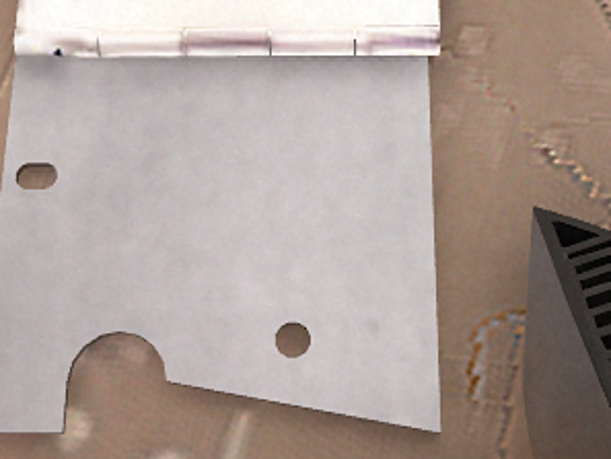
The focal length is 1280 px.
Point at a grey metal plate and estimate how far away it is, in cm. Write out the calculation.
Location: (212, 270)
Endpoints: (206, 56), (206, 390)
Apparent size = 390 - 56 = 334 px
Physical size ≈ 4.5 cm
Depth = focal length × physical size / apparent size = 1280 × 4.5 / 334 = 17.2 cm
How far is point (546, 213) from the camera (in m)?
0.137
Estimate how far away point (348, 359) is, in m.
0.159
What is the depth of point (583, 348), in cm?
11.6
